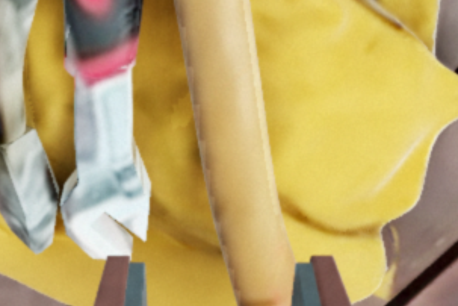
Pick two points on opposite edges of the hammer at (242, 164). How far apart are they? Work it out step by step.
Actual span ≈ 2.2 cm
Opposite edges: (204, 171), (271, 159)
Span in pixels = √((271 - 204)² + (171 - 159)²) = 68 px
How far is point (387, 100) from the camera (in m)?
0.256
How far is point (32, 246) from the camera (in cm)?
25.9
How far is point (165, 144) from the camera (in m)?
0.252
